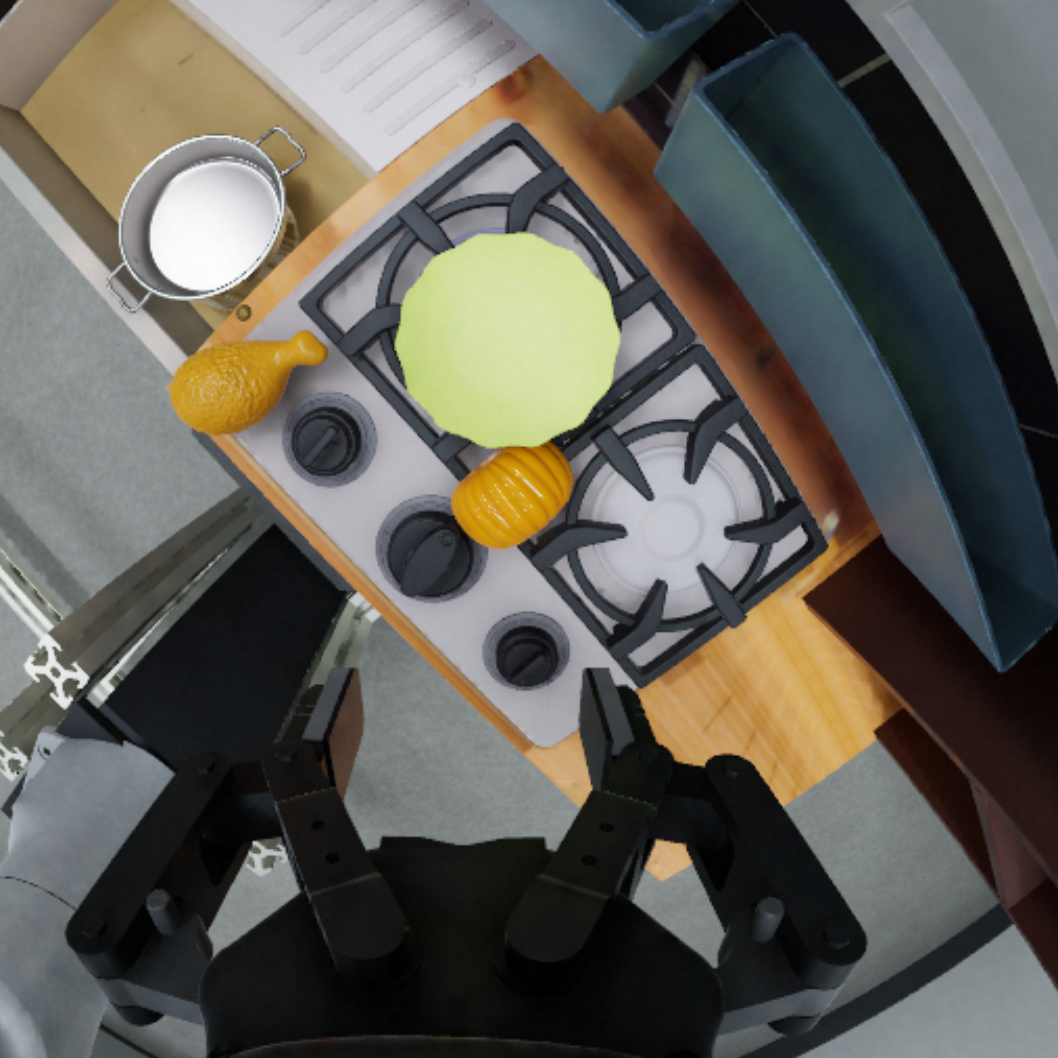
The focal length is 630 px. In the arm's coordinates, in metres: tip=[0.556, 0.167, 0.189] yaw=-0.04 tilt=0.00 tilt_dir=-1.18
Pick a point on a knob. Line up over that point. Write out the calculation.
Knob: pixel (414, 568)
Where the gripper would land: (477, 533)
Gap right in the image ≈ -0.034 m
Gap up in the image ≈ -0.023 m
Image right, in the arm's axes = (cos(yaw), sin(yaw)) = (cos(-0.04), sin(-0.04)) = (0.999, -0.040)
Image up, in the arm's axes = (-sin(yaw), cos(yaw)) = (0.040, 0.999)
Move = gap right * image right + gap up * image up = -0.034 * (0.999, -0.040) + (-0.023) * (0.040, 0.999) = (-0.035, -0.022) m
Target = tip + move = (0.556, 0.167) + (-0.035, -0.022) = (0.521, 0.145) m
Length of the move = sqrt((-0.035)^2 + (-0.022)^2) = 0.041 m
Already lined up (within 0.02 m)? 0.041 >= 0.02, so no
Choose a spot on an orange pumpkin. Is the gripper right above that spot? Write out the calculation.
Orange pumpkin: pixel (508, 508)
Where the gripper would land: (477, 533)
Gap right in the image ≈ 0.014 m
Gap up in the image ≈ 0.016 m
Image right, in the arm's axes = (cos(yaw), sin(yaw)) = (cos(-0.04), sin(-0.04)) = (0.999, -0.040)
Image up, in the arm's axes = (-sin(yaw), cos(yaw)) = (0.040, 0.999)
Move = gap right * image right + gap up * image up = 0.014 * (0.999, -0.040) + 0.016 * (0.040, 0.999) = (0.015, 0.015) m
Target = tip + move = (0.556, 0.167) + (0.015, 0.015) = (0.571, 0.182) m
Length of the move = sqrt(0.015^2 + 0.015^2) = 0.021 m
Lined up (within 0.02 m)? 0.021 >= 0.02, so no
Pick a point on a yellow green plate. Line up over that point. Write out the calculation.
Yellow green plate: pixel (522, 349)
Where the gripper would land: (477, 533)
Gap right in the image ≈ 0.021 m
Gap up in the image ≈ 0.091 m
Image right, in the arm's axes = (cos(yaw), sin(yaw)) = (cos(-0.04), sin(-0.04)) = (0.999, -0.040)
Image up, in the arm's axes = (-sin(yaw), cos(yaw)) = (0.040, 0.999)
Move = gap right * image right + gap up * image up = 0.021 * (0.999, -0.040) + 0.091 * (0.040, 0.999) = (0.025, 0.090) m
Target = tip + move = (0.556, 0.167) + (0.025, 0.090) = (0.581, 0.257) m
Length of the move = sqrt(0.025^2 + 0.090^2) = 0.093 m
Already lined up (within 0.02 m)? 0.093 >= 0.02, so no
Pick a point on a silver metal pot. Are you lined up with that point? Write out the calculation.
Silver metal pot: pixel (203, 236)
Where the gripper would land: (477, 533)
Gap right in the image ≈ -0.174 m
Gap up in the image ≈ 0.174 m
Image right, in the arm's axes = (cos(yaw), sin(yaw)) = (cos(-0.04), sin(-0.04)) = (0.999, -0.040)
Image up, in the arm's axes = (-sin(yaw), cos(yaw)) = (0.040, 0.999)
Move = gap right * image right + gap up * image up = -0.174 * (0.999, -0.040) + 0.174 * (0.040, 0.999) = (-0.167, 0.181) m
Target = tip + move = (0.556, 0.167) + (-0.167, 0.181) = (0.389, 0.348) m
Length of the move = sqrt((-0.167)^2 + 0.181^2) = 0.246 m
Lined up (within 0.02 m)? 0.246 >= 0.02, so no
